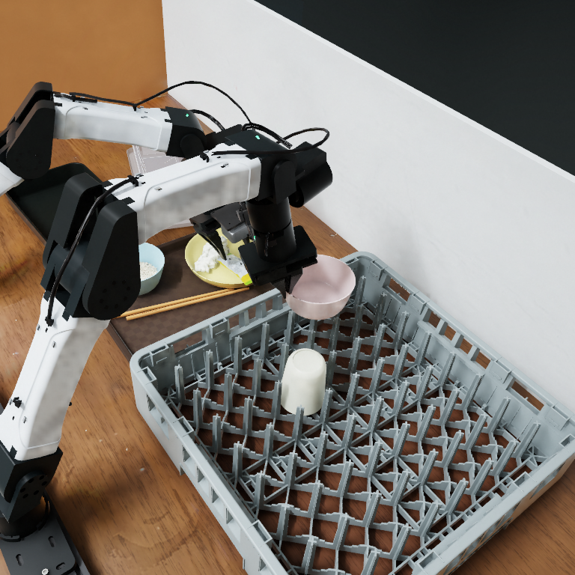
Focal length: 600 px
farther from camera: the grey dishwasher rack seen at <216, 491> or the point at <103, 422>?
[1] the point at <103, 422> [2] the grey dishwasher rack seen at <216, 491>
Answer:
[1] the point at <103, 422>
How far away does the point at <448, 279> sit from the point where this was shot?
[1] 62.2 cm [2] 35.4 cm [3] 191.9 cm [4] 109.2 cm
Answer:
[4] 109.2 cm
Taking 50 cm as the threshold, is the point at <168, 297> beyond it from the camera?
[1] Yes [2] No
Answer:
[1] Yes
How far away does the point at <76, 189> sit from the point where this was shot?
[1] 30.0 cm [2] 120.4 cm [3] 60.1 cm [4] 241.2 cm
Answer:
[3] 60.1 cm
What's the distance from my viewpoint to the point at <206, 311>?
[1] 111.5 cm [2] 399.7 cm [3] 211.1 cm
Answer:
[1] 111.5 cm
